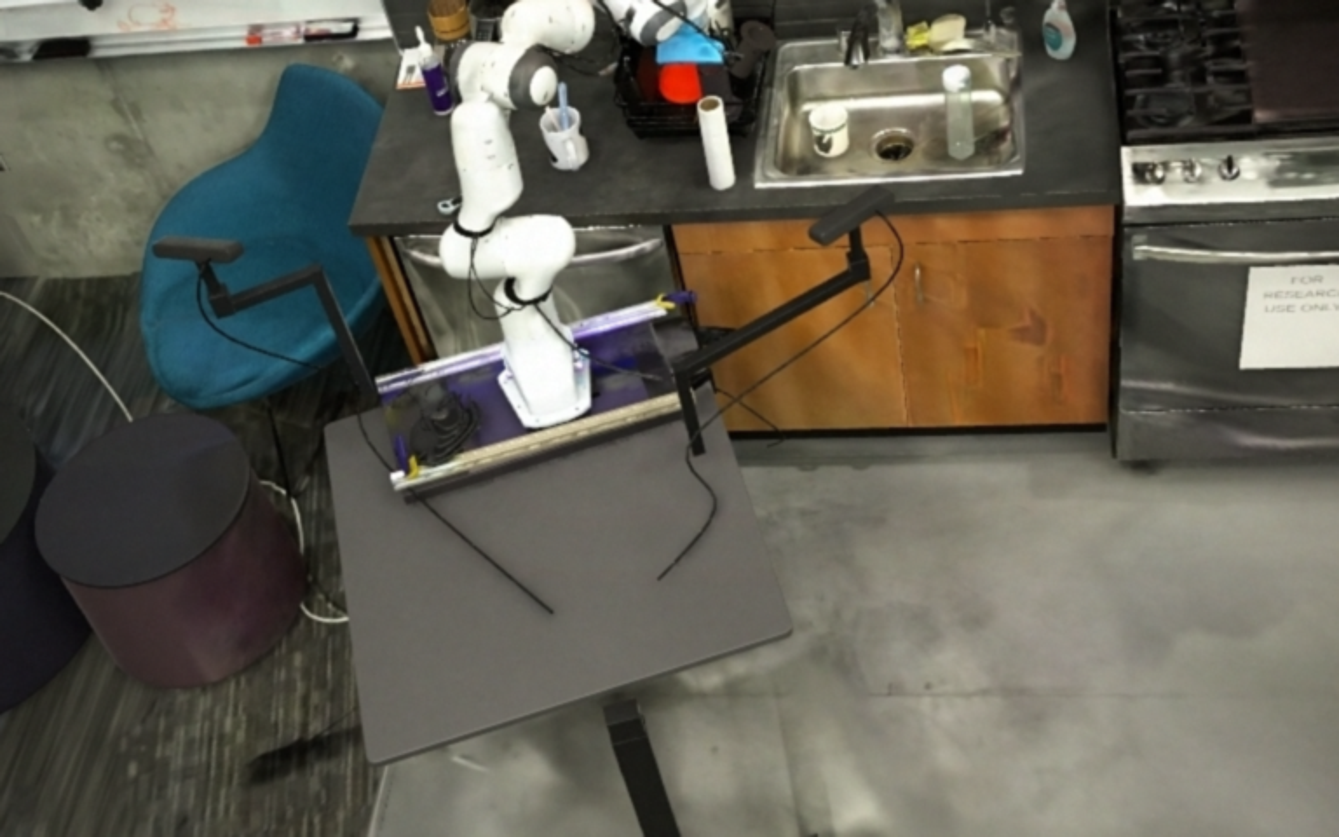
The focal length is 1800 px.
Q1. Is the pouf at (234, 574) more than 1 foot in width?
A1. Yes

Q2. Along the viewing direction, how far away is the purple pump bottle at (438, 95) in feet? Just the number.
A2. 13.3

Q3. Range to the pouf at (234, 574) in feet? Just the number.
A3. 13.3

